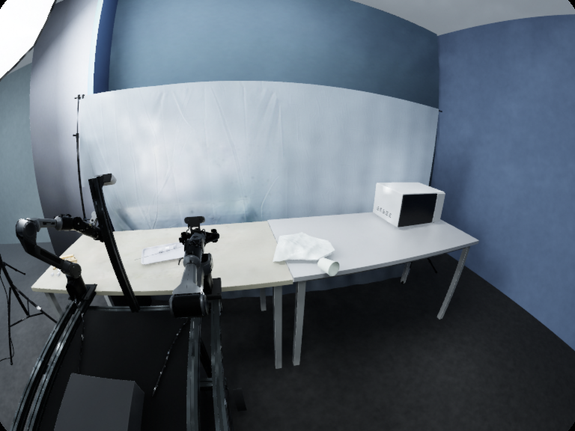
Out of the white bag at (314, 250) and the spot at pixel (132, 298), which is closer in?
Going with the spot at pixel (132, 298).
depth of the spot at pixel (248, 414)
Estimated at 100.1 cm.
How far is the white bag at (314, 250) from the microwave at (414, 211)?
83.2 cm or so.
